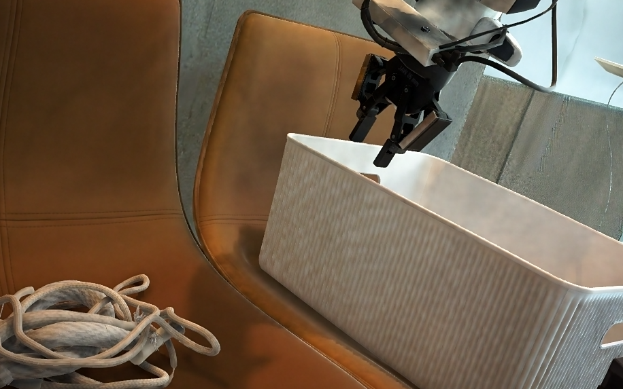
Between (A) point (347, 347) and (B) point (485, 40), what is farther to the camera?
(B) point (485, 40)

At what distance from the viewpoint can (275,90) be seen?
2.936 ft

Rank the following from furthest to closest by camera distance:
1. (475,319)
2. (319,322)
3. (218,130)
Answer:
1. (218,130)
2. (319,322)
3. (475,319)

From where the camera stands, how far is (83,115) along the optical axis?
772 mm

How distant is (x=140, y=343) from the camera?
0.60m

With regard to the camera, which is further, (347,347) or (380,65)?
(380,65)

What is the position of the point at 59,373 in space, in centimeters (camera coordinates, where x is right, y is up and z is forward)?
(-19.1, -13.6, 56.6)

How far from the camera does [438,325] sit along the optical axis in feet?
2.19

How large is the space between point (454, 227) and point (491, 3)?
22.7cm

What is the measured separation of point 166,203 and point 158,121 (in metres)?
0.09

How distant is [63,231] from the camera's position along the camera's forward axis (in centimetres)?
75.7

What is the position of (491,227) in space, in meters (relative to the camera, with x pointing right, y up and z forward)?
(0.230, -0.043, 0.951)

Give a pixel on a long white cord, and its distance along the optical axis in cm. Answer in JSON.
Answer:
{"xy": [97, 362], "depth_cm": 56.1}

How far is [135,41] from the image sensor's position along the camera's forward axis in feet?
2.56

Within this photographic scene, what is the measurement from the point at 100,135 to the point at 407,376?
1.314ft

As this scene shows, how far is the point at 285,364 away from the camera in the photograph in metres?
0.66

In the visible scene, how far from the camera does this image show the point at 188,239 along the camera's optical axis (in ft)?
2.72

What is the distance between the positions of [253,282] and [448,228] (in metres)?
0.24
